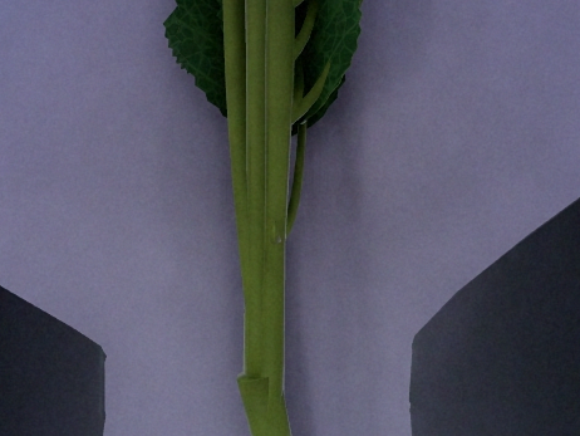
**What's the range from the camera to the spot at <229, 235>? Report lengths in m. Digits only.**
0.136

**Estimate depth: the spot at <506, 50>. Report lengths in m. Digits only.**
0.128

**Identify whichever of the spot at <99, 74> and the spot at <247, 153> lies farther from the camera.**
spot at <99, 74>

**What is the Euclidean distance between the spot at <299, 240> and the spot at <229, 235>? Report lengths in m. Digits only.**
0.014

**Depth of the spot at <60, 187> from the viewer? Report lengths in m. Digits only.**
0.143

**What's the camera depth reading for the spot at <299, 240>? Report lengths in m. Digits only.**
0.134

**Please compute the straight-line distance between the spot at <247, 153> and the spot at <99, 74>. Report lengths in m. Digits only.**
0.048

